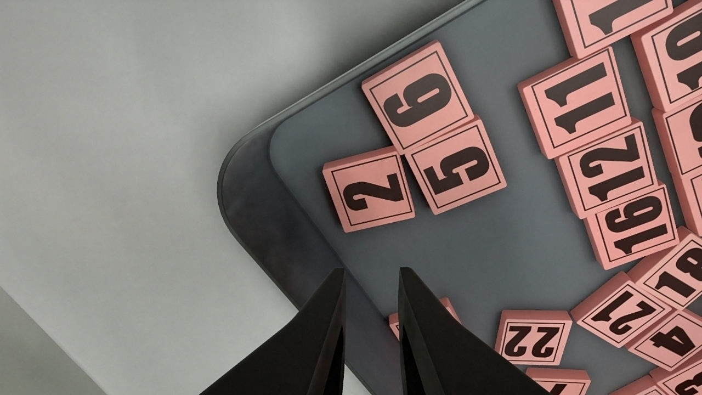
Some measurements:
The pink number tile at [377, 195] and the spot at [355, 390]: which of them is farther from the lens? spot at [355, 390]
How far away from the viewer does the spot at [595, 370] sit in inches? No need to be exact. 9
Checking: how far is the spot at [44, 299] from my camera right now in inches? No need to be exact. 9
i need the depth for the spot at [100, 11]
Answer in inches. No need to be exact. 6
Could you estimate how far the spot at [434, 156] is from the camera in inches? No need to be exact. 6
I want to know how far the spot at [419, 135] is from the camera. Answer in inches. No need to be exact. 6
